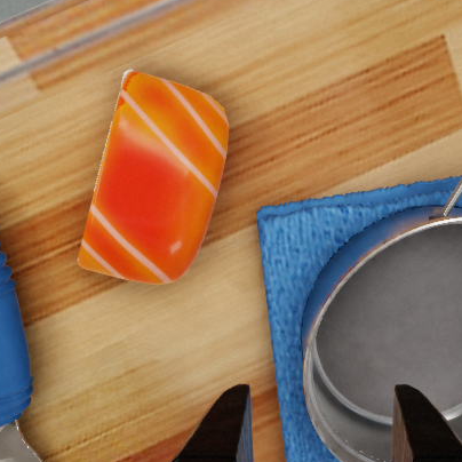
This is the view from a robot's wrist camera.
(1) Relative to my fingertips, how far to the side is the silver metal pot? Answer in m. Number only. Count left as positive.
Solution: -0.042
(2) In which direction and by how much should the end effector translate sideways to align with the fork? Answer in m. Number only. Count left as positive.
Solution: 0.101
(3) Forward distance along the approach axis, fingertips to the silver metal pot? Answer in m. Number only.
Solution: 0.067
(4) how far r the fingers from the point at column 317, row 236
Answer in m. Number only.
Solution: 0.066
(5) What's the along-axis gap between the gripper tips and the fork? Answer in m. Number only.
Solution: 0.029
